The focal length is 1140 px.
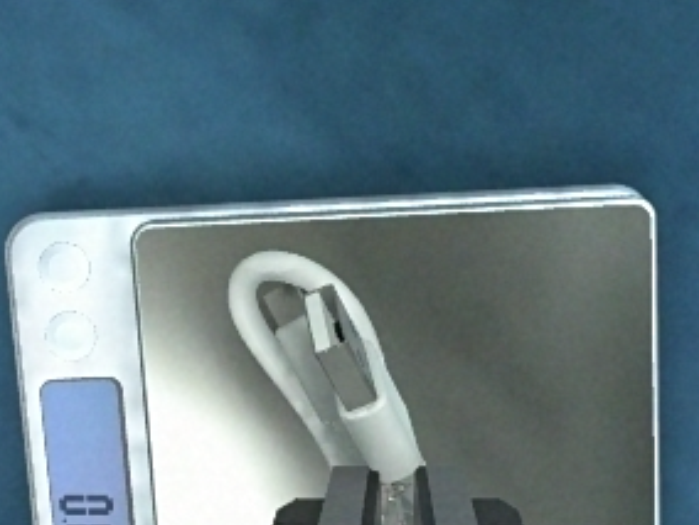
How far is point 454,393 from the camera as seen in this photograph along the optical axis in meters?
0.210

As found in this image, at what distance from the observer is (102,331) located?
0.218 metres

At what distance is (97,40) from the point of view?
0.223 m

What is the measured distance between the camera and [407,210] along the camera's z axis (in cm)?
20.7

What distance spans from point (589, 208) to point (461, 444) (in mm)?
49

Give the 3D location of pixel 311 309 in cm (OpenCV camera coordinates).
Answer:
(-0.5, 0.6, 14.9)

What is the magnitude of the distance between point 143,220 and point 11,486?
64mm

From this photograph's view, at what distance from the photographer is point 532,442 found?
0.693ft

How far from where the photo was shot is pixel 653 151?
0.731 feet

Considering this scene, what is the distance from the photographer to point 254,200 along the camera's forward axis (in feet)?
0.740

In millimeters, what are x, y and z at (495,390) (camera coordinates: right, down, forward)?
(27, 24, 210)

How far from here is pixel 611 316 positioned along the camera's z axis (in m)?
0.208

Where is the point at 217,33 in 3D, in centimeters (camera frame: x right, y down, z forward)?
(-2.5, -4.3, 22.2)

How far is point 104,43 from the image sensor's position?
223mm
